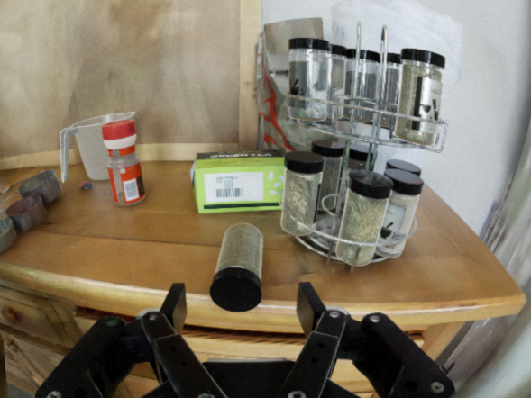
### In the wrist camera image, what side-to-side and up-down translation aligns the tool tip with the metal measuring cups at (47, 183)? Answer in a sentence.
The gripper is lined up with the metal measuring cups once it moves 33.5 cm left and 6.0 cm up.

### Going 30 cm along the direction the fingers point: short of the green box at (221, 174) still? Yes or no?
no

### how far in front of the tool tip is point (302, 250), along the approach
Answer in a sentence.
The axial distance from the jaws to point (302, 250) is 15.1 cm.

### wrist cam: the green box above or below the jaws' center line, how far
Answer in a sentence.
In the wrist view, the vertical jog that puts the tool tip in line with the green box is 6.2 cm up.

### From the jaws, how far left or right is the wire spice rack at (328, 226)? Answer in a sentence.
With respect to the gripper tips, the lateral displacement of the wire spice rack at (328, 226) is 11.9 cm right.

### Vertically, in the tool's frame, how far is it from the tool tip's line to the spice jar at (298, 198)? Answer in a sentence.
Aligning the fingers with the spice jar at (298, 198), as seen in the wrist camera, takes a vertical move of 4.0 cm up.

